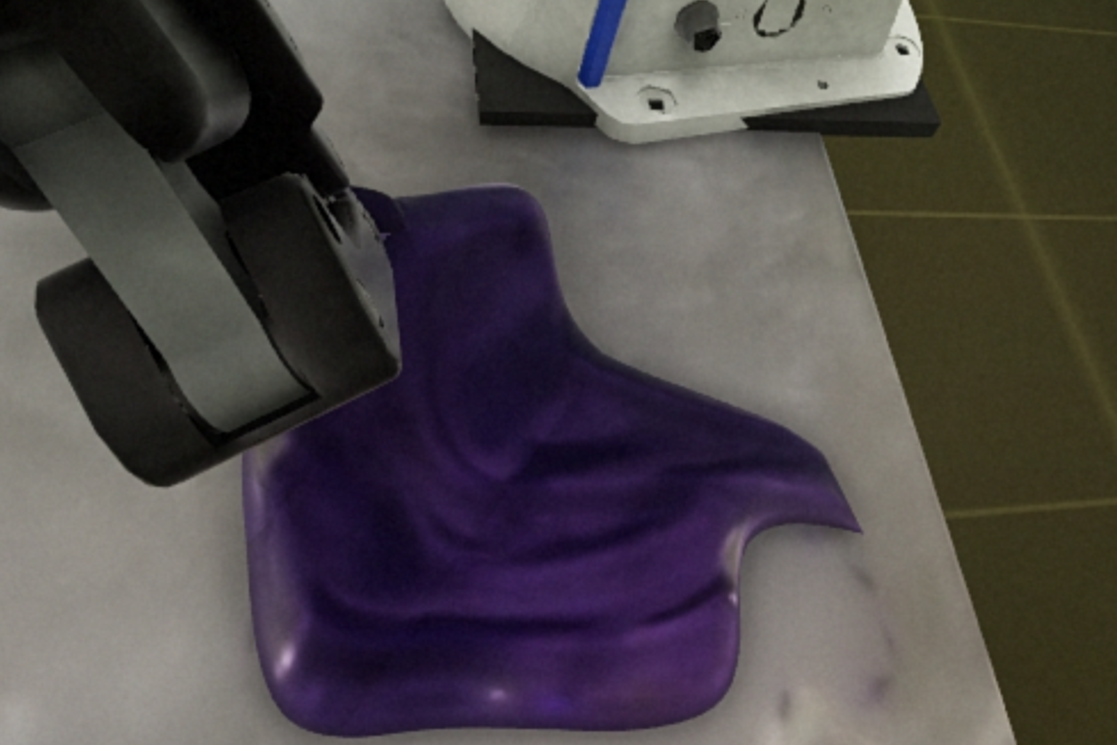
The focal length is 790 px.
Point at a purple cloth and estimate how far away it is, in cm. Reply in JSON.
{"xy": [608, 533], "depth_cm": 23.2}
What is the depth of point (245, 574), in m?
0.214
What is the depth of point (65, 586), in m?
0.204
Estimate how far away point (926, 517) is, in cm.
26.5
